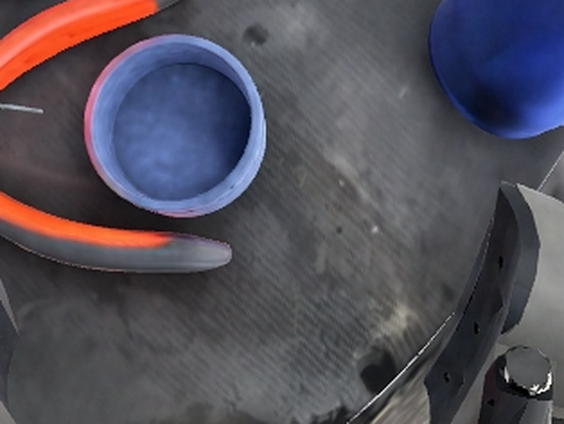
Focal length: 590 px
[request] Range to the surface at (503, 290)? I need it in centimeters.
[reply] Close to 9.2 centimeters.
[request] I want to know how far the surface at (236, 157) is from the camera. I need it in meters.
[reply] Close to 0.220 meters.
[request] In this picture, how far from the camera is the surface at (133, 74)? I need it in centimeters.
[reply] Estimated at 21.3 centimeters.
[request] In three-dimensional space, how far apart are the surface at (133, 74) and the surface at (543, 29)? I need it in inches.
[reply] It's about 5.8 inches.
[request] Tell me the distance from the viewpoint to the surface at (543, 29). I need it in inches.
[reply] Looks like 6.6 inches.
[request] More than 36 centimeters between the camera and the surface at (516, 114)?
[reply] no
